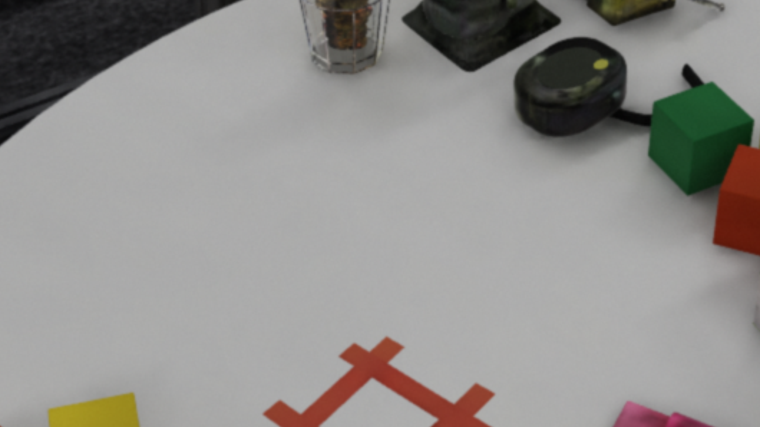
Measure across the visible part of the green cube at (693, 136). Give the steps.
Physical size ≈ 6.8 cm
Edge pixels: (661, 168), (731, 99)
Size in the image = √((731 - 661)² + (168 - 99)²) = 98 px
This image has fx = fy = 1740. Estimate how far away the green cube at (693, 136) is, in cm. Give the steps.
Depth = focal length · physical size / size in the image = 1740 · 6.8 / 98 = 120.7 cm
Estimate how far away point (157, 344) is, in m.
1.095
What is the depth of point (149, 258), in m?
1.158
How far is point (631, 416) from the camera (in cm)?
103.3
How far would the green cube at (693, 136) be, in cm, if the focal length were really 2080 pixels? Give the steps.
Depth = focal length · physical size / size in the image = 2080 · 6.8 / 98 = 144.3 cm
